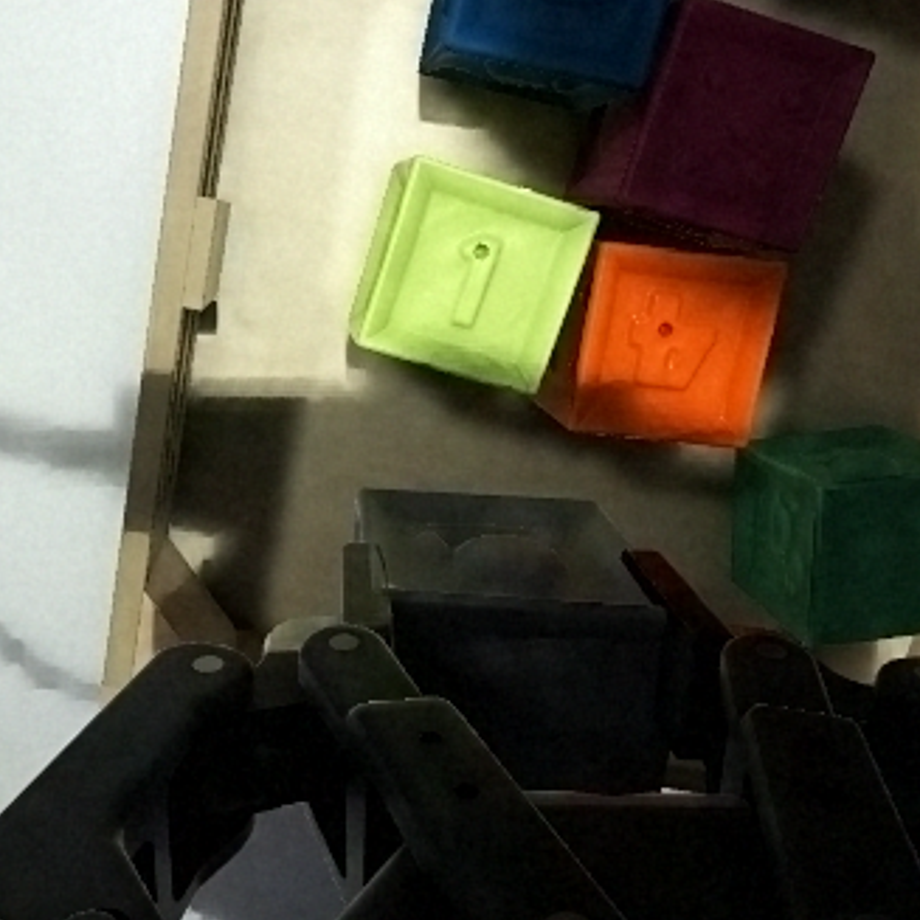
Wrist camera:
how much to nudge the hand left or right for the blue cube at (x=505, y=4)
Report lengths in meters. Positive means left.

-0.013

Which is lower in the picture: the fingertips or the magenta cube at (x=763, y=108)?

The fingertips

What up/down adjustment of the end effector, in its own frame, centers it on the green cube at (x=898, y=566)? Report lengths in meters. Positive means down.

0.037

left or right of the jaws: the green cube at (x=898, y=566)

right

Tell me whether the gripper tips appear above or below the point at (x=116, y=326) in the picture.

Below

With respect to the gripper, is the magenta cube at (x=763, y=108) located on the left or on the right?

right

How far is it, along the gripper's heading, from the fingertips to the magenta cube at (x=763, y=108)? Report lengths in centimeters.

9.4

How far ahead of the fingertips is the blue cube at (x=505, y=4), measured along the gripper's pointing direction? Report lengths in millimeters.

94

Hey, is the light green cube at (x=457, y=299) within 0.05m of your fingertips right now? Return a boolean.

False

